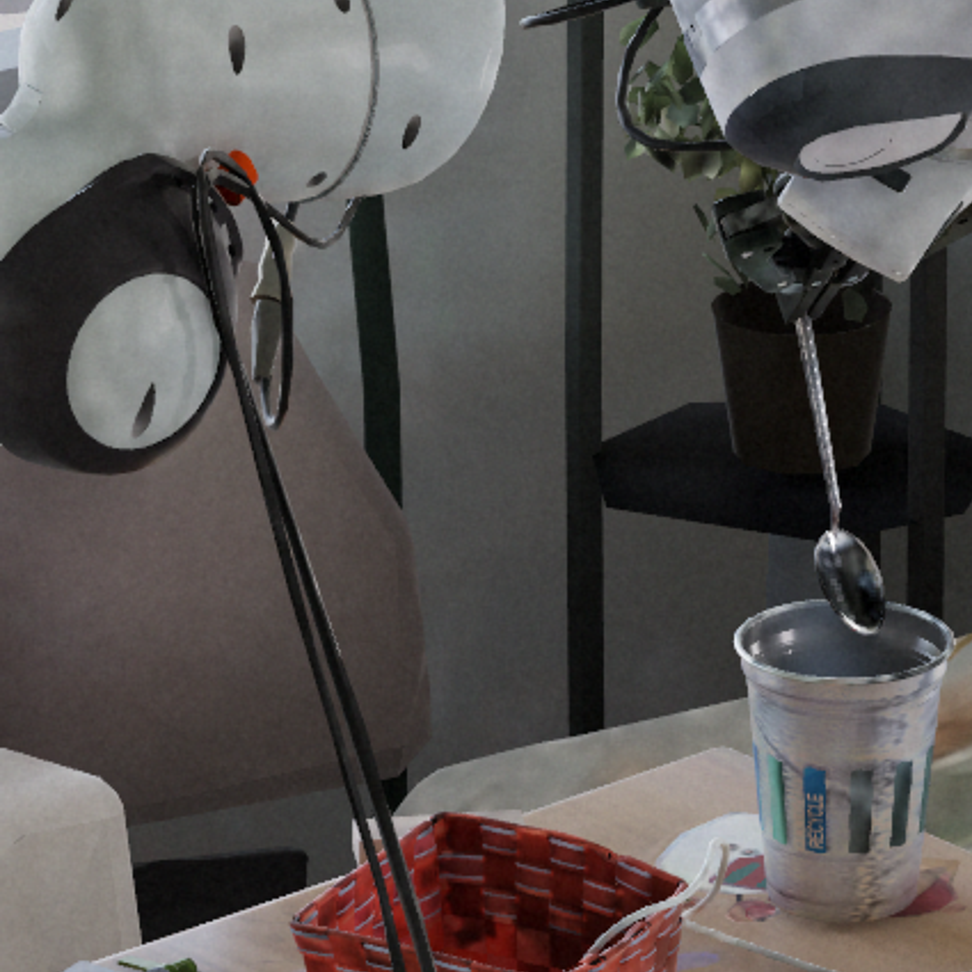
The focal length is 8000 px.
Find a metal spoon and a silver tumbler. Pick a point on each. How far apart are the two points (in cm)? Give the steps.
Metal spoon: at (847, 554), depth: about 352.5 cm
Silver tumbler: at (872, 705), depth: about 349.8 cm
Difference in the image plane: about 6.7 cm
Depth difference = 352.5 - 349.8 = 2.7 cm
Distance = sqrt(difference in the image plane^2 + depth difference^2) = sqrt(6.7^2 + 2.7^2) = 7.2 cm
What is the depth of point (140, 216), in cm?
294.2
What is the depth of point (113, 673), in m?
4.803
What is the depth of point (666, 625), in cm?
537.7
